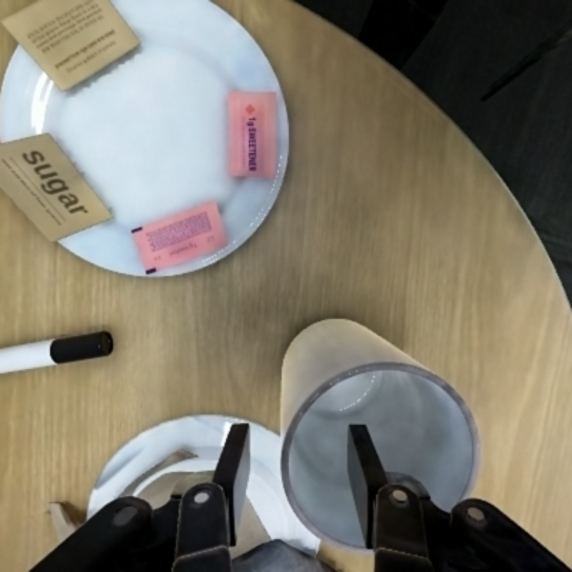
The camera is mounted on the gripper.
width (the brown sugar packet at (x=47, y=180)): 0.05 metres.
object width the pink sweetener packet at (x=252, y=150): 0.03 metres.
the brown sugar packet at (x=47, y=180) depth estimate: 0.23 metres.
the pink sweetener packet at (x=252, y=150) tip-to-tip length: 0.06 metres.
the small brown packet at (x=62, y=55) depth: 0.22 metres.
